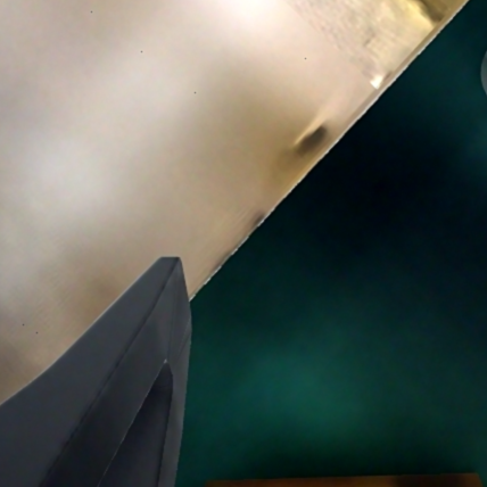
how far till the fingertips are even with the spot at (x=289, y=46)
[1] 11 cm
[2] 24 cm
[2]
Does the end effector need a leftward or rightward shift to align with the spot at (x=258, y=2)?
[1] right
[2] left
[2]
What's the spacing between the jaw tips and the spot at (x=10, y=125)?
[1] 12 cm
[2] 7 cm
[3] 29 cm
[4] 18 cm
[3]
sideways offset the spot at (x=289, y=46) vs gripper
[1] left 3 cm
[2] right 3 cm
[1]
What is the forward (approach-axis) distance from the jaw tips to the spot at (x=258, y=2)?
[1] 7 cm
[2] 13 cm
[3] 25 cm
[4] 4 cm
[3]
